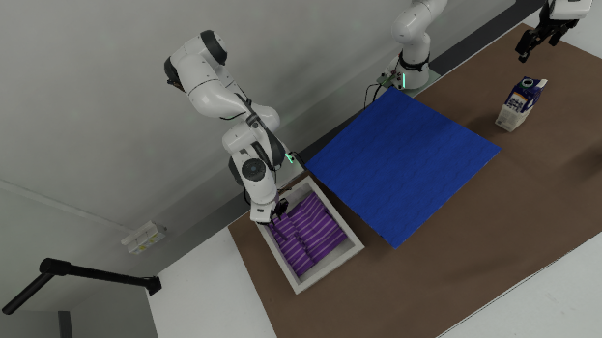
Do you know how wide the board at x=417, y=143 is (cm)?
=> 50.1
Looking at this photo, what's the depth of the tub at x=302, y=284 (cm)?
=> 102.5
